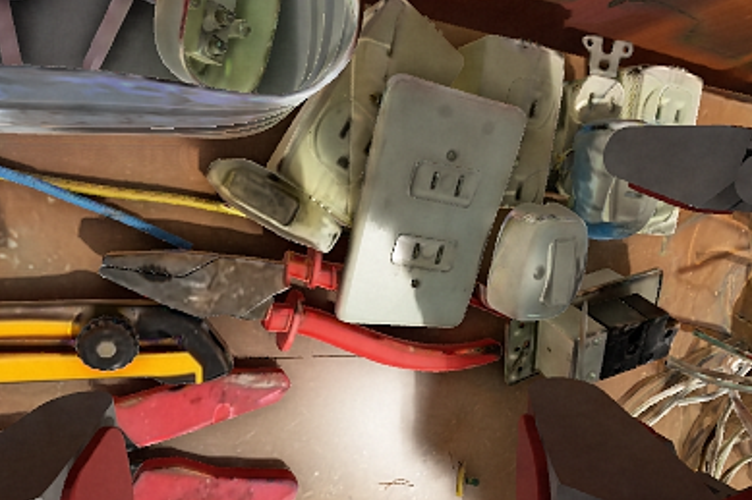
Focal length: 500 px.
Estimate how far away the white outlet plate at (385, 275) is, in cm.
23.2
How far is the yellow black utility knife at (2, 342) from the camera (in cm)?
19.5
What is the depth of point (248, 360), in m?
0.247
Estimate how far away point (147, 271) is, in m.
0.205
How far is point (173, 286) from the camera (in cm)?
20.9
